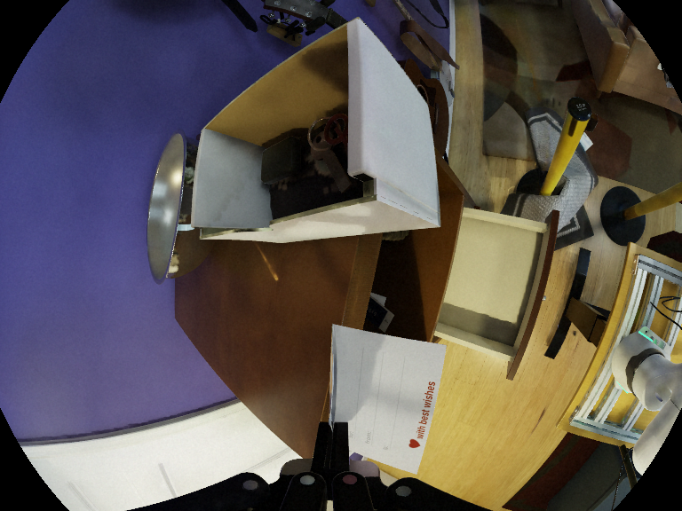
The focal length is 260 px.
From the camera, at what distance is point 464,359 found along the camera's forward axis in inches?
56.29

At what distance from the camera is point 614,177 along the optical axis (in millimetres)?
833

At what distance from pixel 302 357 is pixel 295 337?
0.062ft

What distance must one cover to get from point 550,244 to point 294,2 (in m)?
0.708

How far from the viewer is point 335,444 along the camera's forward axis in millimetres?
88

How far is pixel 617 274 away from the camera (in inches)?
33.33

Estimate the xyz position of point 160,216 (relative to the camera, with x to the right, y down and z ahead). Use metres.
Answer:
(-0.286, -0.062, 0.334)

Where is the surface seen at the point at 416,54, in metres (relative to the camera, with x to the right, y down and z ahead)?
(0.344, -0.910, 0.880)

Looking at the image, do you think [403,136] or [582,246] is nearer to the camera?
[403,136]

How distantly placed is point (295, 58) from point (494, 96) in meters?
1.847

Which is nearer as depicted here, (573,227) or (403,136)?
(403,136)

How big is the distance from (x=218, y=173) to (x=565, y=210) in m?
1.433

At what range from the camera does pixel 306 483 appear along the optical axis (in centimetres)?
6.0

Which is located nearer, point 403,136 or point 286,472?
point 286,472

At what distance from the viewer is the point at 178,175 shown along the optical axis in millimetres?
328

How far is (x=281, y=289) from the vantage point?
22.4 cm

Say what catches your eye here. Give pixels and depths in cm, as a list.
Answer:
- barrier post [623,219]: 78.6 cm
- greeting card [388,428]: 12.5 cm
- small dark box [272,166]: 17.9 cm
- open box [313,79]: 11.8 cm

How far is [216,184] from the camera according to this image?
6.58 inches
